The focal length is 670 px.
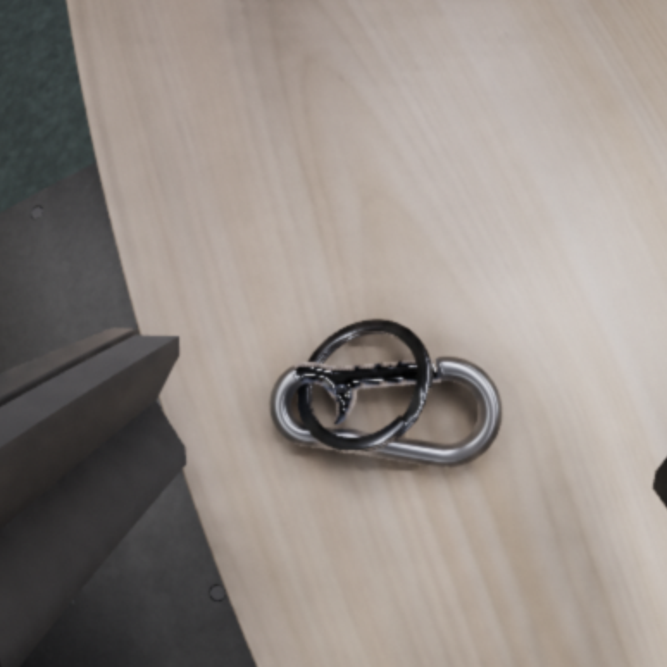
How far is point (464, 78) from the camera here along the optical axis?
0.160 metres

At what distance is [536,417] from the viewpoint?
14.0 cm

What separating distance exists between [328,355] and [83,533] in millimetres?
81

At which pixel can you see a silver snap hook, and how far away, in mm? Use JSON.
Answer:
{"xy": [378, 442], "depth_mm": 128}

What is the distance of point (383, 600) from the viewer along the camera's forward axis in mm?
135

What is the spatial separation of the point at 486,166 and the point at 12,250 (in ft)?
1.189

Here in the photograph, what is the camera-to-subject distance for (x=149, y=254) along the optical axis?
16.0cm

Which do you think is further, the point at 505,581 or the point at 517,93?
the point at 517,93

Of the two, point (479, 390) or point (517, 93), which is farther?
point (517, 93)

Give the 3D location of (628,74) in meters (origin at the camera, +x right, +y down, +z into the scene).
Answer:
(0.075, -0.070, 0.155)

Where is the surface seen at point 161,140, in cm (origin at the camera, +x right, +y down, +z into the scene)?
(-4.5, -5.1, 16.7)

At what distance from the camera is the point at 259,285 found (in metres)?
0.154

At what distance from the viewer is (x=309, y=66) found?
166 millimetres

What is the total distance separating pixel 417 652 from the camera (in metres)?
0.132

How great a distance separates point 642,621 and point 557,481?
3.8 centimetres

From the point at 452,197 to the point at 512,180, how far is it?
0.050 ft

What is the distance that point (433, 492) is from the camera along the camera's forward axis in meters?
0.139
